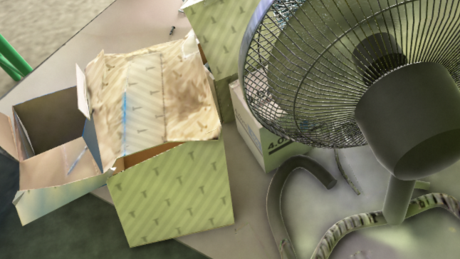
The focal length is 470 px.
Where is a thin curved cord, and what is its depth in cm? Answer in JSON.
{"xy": [344, 174], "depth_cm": 66.8}
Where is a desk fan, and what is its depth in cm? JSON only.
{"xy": [360, 73], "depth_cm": 51.3}
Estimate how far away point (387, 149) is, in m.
0.44
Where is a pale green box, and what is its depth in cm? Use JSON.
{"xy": [179, 163], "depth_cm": 57.6}
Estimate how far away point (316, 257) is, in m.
0.58
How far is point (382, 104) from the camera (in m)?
0.45
